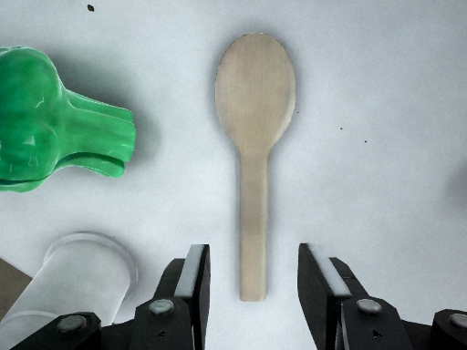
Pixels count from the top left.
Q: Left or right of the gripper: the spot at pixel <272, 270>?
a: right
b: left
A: a
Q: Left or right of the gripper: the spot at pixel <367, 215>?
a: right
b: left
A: a
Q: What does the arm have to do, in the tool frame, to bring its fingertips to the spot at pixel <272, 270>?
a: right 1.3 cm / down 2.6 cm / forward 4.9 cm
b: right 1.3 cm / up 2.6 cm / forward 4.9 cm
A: a
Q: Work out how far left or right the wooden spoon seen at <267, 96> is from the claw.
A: Right 0.7 cm.
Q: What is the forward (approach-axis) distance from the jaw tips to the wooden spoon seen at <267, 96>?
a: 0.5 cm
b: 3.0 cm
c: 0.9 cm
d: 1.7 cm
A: b
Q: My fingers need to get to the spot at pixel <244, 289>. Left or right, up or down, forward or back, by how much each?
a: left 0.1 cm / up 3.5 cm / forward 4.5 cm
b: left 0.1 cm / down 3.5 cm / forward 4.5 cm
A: b
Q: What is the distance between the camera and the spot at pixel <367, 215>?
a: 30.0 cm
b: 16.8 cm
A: b
